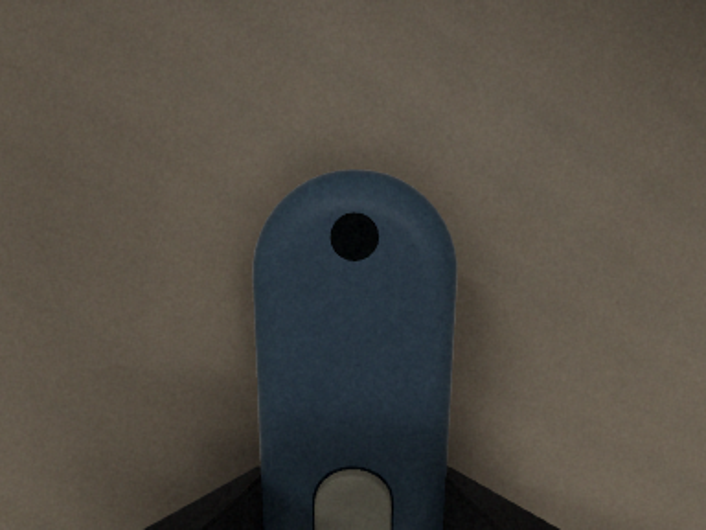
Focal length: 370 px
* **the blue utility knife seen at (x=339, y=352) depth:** 2.0 inches
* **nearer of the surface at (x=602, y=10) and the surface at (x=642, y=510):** the surface at (x=602, y=10)
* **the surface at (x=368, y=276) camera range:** 1.9 inches
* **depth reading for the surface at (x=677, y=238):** 3.1 inches
